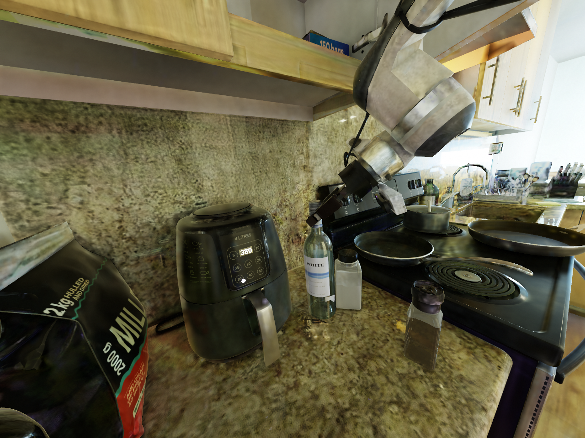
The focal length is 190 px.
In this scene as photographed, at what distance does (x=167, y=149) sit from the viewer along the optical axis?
1.644ft

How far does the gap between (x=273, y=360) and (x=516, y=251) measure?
2.953 feet

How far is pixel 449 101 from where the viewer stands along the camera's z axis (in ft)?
0.78

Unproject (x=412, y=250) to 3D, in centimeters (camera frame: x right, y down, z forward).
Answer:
(47.4, 12.4, 74.8)

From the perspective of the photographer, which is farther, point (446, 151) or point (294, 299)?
point (446, 151)

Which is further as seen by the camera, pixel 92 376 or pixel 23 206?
pixel 23 206

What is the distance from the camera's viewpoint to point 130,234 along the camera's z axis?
1.604 ft

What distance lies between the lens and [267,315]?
1.186 ft

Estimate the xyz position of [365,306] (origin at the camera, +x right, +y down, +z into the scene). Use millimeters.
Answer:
(217, 262, 562)

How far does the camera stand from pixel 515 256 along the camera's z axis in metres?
0.67

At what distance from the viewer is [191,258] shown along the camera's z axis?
363mm

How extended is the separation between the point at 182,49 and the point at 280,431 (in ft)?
1.98

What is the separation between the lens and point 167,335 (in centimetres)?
51.5

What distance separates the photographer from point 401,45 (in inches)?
9.22

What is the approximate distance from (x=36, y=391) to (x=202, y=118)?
0.59 m

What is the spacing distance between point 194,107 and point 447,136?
57.6 cm

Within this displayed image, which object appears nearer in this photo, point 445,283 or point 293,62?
point 293,62
